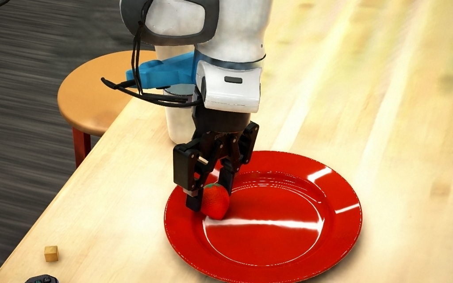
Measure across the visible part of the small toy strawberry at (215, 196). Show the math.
Real size ≈ 4.6 cm
Edge pixels: (213, 218), (217, 183)
Size in the image = √((217 − 213)² + (218 − 183)²) = 35 px
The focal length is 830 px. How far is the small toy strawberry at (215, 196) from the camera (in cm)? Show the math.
Distance = focal length × real size ÷ size in the image = 830 × 4.6 ÷ 35 = 109.1 cm
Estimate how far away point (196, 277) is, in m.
1.035
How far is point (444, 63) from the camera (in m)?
1.397
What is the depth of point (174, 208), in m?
1.107
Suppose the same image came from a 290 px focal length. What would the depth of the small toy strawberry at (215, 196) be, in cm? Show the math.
Distance = focal length × real size ÷ size in the image = 290 × 4.6 ÷ 35 = 38.1 cm
